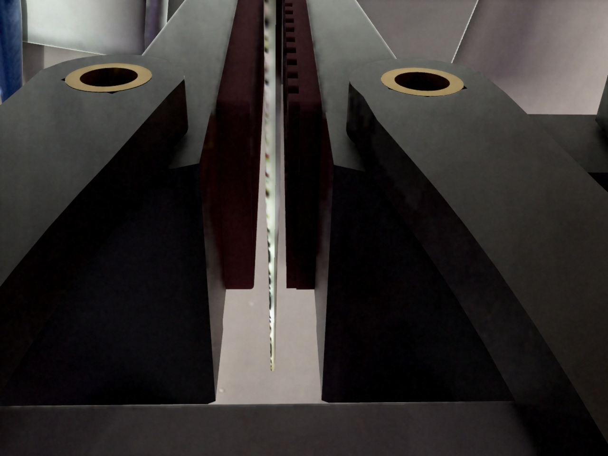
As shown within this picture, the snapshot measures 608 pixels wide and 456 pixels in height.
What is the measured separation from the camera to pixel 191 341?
0.05 m

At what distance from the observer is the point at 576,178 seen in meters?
0.04

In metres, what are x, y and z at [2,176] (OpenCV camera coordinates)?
(-0.016, -0.003, 0.034)

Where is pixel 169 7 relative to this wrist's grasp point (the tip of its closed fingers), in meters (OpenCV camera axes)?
(-0.025, -0.013, 0.030)

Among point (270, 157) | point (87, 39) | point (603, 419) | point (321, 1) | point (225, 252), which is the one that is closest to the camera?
point (603, 419)

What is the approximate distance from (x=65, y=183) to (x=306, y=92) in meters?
0.03

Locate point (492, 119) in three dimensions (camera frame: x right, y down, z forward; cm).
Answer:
(1.2, -0.7, 4.2)

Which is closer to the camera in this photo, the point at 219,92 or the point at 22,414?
the point at 22,414

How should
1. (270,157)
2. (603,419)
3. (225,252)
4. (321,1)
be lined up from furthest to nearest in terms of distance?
(270,157) → (321,1) → (225,252) → (603,419)

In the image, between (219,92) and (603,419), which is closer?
(603,419)

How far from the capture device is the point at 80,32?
0.15 m

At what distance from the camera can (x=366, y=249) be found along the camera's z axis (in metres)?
0.05

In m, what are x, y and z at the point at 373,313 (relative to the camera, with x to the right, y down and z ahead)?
(0.006, 0.007, 0.052)

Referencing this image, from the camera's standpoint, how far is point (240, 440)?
26 millimetres

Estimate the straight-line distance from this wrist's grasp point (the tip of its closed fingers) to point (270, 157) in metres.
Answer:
0.03

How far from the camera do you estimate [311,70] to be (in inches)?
2.63

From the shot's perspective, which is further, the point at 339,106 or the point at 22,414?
the point at 339,106

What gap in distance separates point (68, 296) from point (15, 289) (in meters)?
0.02

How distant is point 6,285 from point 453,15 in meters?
0.14

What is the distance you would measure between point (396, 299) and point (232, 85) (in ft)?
0.09

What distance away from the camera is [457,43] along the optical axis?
158mm

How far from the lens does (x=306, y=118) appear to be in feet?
0.20

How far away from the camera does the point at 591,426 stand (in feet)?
0.07

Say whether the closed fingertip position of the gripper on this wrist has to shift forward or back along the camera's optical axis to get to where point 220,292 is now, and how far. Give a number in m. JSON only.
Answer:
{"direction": "back", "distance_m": 0.058}

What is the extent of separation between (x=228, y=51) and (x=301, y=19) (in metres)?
0.02

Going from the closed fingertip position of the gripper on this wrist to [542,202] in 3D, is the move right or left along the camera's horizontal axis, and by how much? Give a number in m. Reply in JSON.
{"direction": "right", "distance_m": 0.018}
